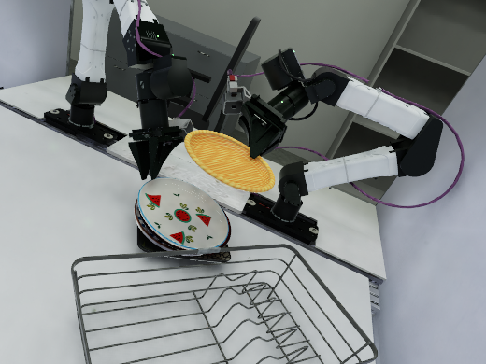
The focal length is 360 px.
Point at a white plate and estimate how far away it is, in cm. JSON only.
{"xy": [190, 227], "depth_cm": 72.8}
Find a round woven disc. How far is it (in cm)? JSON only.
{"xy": [222, 152], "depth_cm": 68.0}
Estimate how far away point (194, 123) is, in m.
2.15
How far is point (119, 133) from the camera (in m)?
1.27
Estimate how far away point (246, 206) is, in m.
0.92
